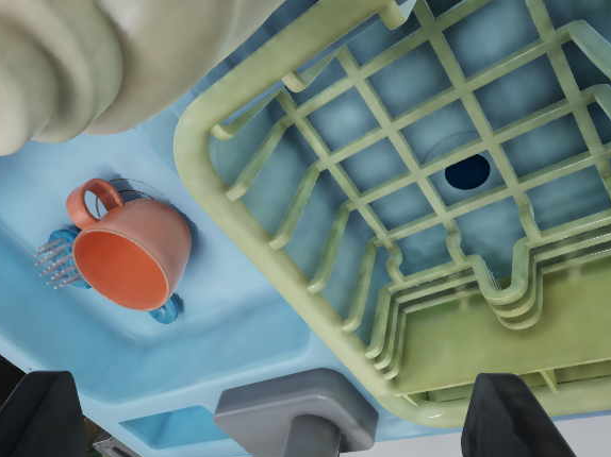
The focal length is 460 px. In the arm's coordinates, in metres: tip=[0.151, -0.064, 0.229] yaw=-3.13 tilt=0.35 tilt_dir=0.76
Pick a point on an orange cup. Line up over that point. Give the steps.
Orange cup: at (131, 239)
Where the gripper would land: (359, 111)
Offset right in the image ≈ -0.102 m
Offset up in the image ≈ -0.061 m
Image right, in the arm's axes = (cos(yaw), sin(yaw)) = (cos(-3.13), sin(-3.13)) = (-1.000, -0.012)
Image up, in the arm's axes = (-sin(yaw), cos(yaw)) = (0.012, -1.000)
Move = offset right × image right + offset up × image up = -0.102 × (-1.000, -0.012) + (-0.061) × (0.012, -1.000) = (0.101, 0.062) m
New position = tip + move = (0.151, -0.064) + (0.101, 0.062) = (0.252, -0.002) m
Distance to move = √(0.101² + 0.062²) = 0.119 m
Lined up to begin with (within 0.02 m)? 0.119 ≥ 0.02, so no
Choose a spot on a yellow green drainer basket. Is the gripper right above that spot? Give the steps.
Yellow green drainer basket: at (472, 327)
Where the gripper would land: (359, 111)
Offset right in the image ≈ 0.063 m
Offset up in the image ≈ -0.077 m
Image right, in the arm's axes = (cos(yaw), sin(yaw)) = (cos(-3.13), sin(-3.13)) = (-1.000, -0.012)
Image up, in the arm's axes = (-sin(yaw), cos(yaw)) = (0.012, -1.000)
Move = offset right × image right + offset up × image up = 0.063 × (-1.000, -0.012) + (-0.077) × (0.012, -1.000) = (-0.064, 0.076) m
New position = tip + move = (0.151, -0.064) + (-0.064, 0.076) = (0.087, 0.012) m
Distance to move = √((-0.064)² + 0.076²) = 0.099 m
Lined up (within 0.02 m)? 0.099 ≥ 0.02, so no
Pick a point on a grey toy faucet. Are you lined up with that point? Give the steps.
Grey toy faucet: at (265, 426)
Where the gripper would land: (359, 111)
Offset right in the image ≈ -0.025 m
Offset up in the image ≈ -0.145 m
Image right, in the arm's axes = (cos(yaw), sin(yaw)) = (cos(-3.13), sin(-3.13)) = (-1.000, -0.012)
Image up, in the arm's axes = (-sin(yaw), cos(yaw)) = (0.012, -1.000)
Move = offset right × image right + offset up × image up = -0.025 × (-1.000, -0.012) + (-0.145) × (0.012, -1.000) = (0.023, 0.145) m
New position = tip + move = (0.151, -0.064) + (0.023, 0.145) = (0.174, 0.081) m
Distance to move = √(0.023² + 0.145²) = 0.147 m
Lined up (within 0.02 m)? 0.147 ≥ 0.02, so no
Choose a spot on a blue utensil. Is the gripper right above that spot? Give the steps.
Blue utensil: at (63, 249)
Where the gripper would land: (359, 111)
Offset right in the image ≈ -0.174 m
Offset up in the image ≈ -0.103 m
Image right, in the arm's axes = (cos(yaw), sin(yaw)) = (cos(-3.13), sin(-3.13)) = (-1.000, -0.012)
Image up, in the arm's axes = (-sin(yaw), cos(yaw)) = (0.012, -1.000)
Move = offset right × image right + offset up × image up = -0.174 × (-1.000, -0.012) + (-0.103) × (0.012, -1.000) = (0.173, 0.105) m
New position = tip + move = (0.151, -0.064) + (0.173, 0.105) = (0.324, 0.041) m
Distance to move = √(0.173² + 0.105²) = 0.202 m
Lined up (within 0.02 m)? 0.202 ≥ 0.02, so no
